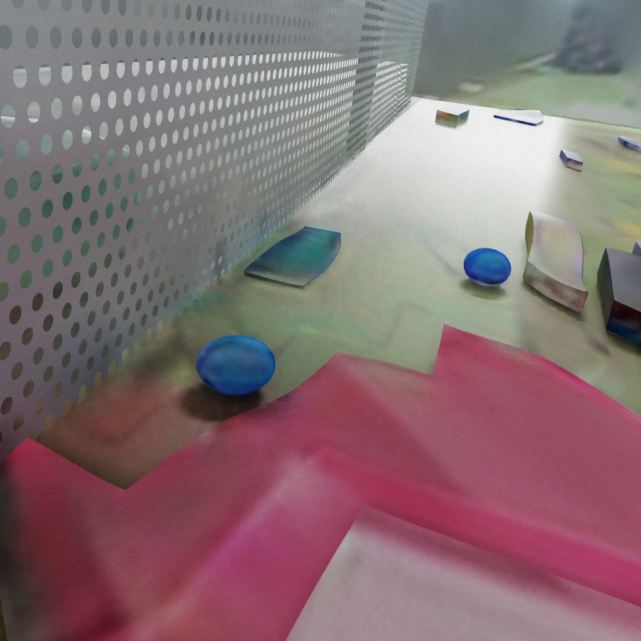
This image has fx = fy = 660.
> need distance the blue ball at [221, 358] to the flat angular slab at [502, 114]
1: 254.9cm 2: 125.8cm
2
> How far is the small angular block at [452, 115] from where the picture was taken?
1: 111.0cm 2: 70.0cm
1
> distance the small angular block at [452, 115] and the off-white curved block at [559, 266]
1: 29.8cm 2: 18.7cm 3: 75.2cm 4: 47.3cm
3
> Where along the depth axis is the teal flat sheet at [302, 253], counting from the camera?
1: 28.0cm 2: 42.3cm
2
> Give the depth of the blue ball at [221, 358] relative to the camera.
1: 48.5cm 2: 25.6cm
2
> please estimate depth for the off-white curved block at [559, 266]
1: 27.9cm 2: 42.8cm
2
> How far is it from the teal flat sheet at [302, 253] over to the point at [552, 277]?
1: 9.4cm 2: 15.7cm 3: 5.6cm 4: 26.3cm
2
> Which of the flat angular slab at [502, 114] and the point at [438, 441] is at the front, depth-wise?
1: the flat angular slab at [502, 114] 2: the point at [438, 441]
2
